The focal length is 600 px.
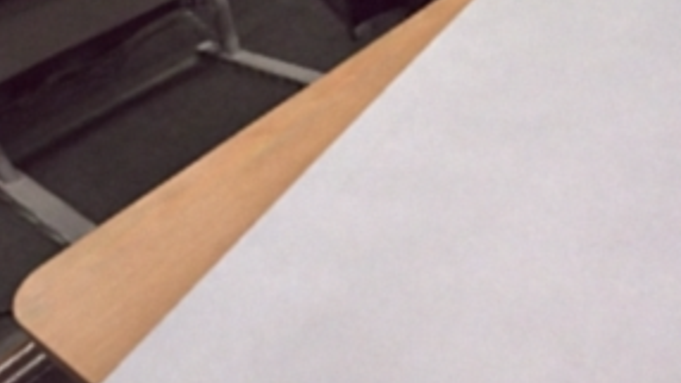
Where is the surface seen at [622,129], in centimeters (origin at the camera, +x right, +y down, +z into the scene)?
(12.3, -2.6, 26.2)

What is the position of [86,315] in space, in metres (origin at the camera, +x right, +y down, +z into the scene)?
(-0.102, 0.051, 0.240)

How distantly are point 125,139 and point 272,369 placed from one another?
5.247 feet

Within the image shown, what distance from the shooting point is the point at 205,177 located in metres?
0.307

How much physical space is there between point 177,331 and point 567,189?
0.155 metres

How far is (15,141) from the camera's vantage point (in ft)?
5.665

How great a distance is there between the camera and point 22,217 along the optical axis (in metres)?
1.427

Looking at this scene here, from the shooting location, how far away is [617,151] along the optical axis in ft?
0.820

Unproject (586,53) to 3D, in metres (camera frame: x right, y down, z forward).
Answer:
(0.130, -0.071, 0.320)

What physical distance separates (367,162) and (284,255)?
0.064m

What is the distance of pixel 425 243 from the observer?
21.8 centimetres

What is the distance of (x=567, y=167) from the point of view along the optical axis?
0.245 meters

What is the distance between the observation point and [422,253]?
214 millimetres

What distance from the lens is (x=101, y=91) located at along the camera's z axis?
6.294ft

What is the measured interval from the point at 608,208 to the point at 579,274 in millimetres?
38

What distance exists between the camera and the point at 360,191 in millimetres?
246
